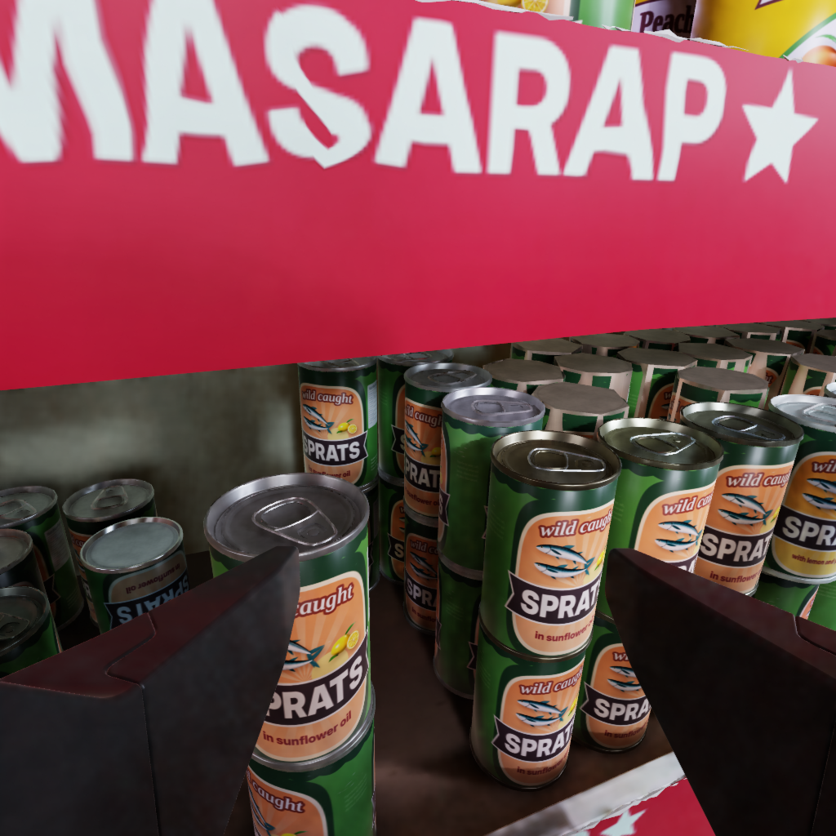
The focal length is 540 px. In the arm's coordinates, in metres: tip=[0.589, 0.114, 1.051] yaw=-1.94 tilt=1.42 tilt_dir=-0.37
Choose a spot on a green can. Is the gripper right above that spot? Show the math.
Green can: at (566, 510)
Going straight down, the gripper lands: below the image
Error right in the image: about 0.051 m
Error up in the image: about 0.092 m
Image right, in the arm's axes = (cos(yaw), sin(yaw)) = (cos(-1.94), sin(-1.94)) = (-0.361, -0.933)
Image up, in the arm's axes = (-sin(yaw), cos(yaw)) = (0.933, -0.361)
Move = error right * image right + error up * image up = 0.051 * (-0.361, -0.933) + 0.092 * (0.933, -0.361) = (0.067, -0.081) m
Goal = tip + move = (0.589, 0.114) + (0.067, -0.081) = (0.656, 0.033) m
Distance to move = sqrt(0.067^2 + (-0.081)^2) = 0.105 m
Lined up (within 0.02 m)? 0.105 >= 0.02, so no
